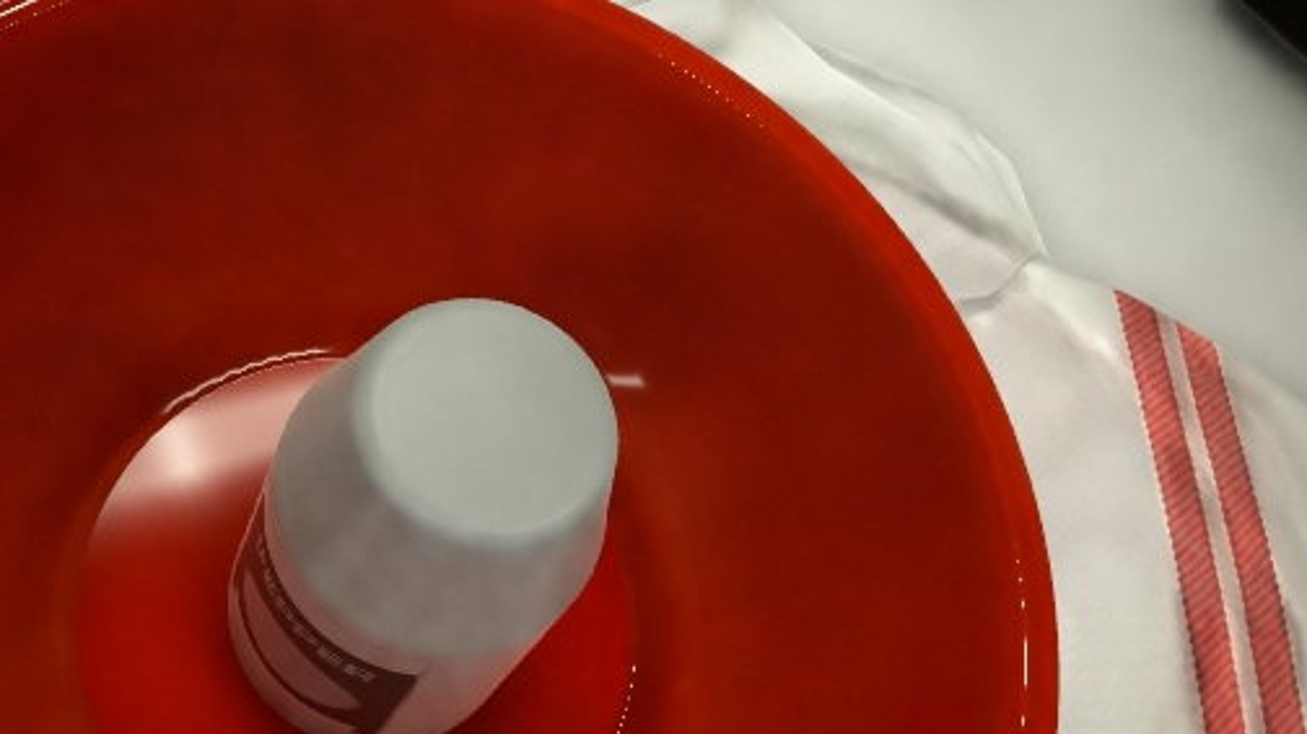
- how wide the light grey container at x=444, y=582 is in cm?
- 3.7 centimeters
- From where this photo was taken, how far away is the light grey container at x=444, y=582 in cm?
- 11.5 centimeters
